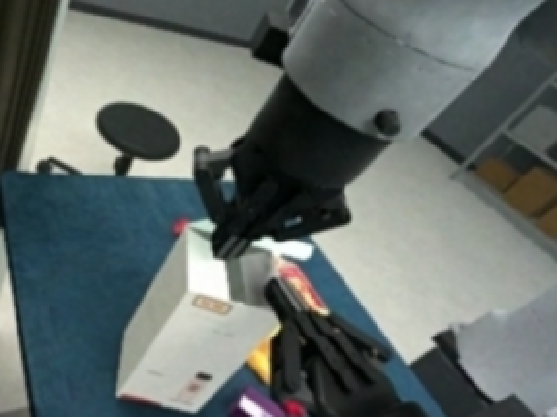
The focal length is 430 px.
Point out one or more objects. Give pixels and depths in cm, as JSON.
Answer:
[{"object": "stool", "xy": [121, 117], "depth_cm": 144.7}, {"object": "small purple box", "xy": [247, 402], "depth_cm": 54.6}]

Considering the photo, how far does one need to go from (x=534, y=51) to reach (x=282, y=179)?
14.6 cm

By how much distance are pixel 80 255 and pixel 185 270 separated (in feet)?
0.870

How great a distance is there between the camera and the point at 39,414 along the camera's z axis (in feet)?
1.351

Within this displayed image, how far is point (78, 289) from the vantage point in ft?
1.773

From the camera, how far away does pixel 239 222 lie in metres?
0.334

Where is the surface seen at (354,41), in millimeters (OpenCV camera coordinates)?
(29, -79, 220)

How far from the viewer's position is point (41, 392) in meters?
0.426

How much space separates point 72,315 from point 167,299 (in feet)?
0.590

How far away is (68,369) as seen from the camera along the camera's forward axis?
46.2 centimetres

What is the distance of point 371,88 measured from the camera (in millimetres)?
228

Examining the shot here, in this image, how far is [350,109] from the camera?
0.236 m

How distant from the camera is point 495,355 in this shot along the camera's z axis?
2.817 feet

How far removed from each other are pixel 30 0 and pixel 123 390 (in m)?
0.526

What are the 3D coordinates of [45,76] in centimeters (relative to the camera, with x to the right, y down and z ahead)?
(-41.3, -23.3, 65.9)
